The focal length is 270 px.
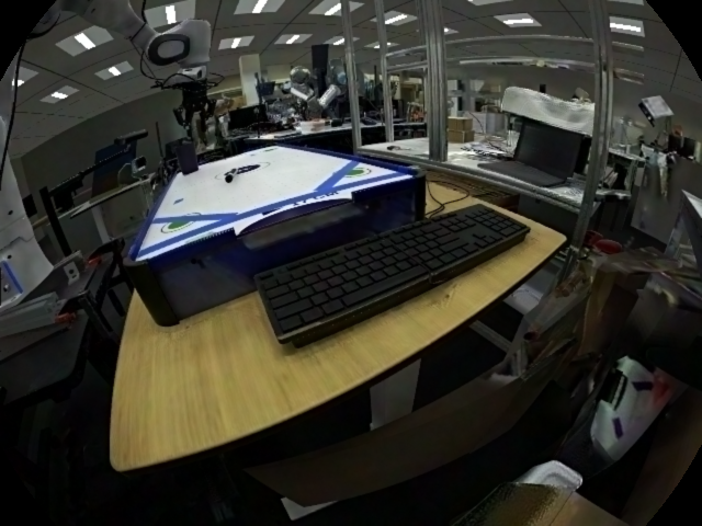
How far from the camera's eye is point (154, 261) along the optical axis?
268mm

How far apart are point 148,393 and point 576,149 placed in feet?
4.229

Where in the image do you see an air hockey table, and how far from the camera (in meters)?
[199,261], 0.304 meters

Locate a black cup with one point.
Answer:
(189, 149)

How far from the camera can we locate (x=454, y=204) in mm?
579

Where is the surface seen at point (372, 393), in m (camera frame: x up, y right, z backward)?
(-0.241, 0.039, -0.461)

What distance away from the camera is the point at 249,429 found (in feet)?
0.638

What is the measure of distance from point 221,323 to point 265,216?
15.8 centimetres

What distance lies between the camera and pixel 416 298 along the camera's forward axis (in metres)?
0.325

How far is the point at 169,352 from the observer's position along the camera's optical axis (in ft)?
0.889

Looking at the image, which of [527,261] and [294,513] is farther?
[294,513]

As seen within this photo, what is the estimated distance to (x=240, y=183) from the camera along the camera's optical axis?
0.571m

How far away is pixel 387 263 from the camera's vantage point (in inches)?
13.44

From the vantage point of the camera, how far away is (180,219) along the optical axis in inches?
16.22

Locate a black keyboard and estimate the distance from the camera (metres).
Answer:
(441, 253), 0.351 metres

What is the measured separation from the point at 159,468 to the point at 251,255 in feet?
0.906

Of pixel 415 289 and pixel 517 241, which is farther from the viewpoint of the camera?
pixel 517 241

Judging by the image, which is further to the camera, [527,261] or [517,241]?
[517,241]

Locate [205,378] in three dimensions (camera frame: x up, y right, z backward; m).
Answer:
(-0.122, -0.153, -0.241)

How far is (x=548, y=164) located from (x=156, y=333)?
1264mm

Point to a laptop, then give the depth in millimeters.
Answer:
(547,140), 812 millimeters
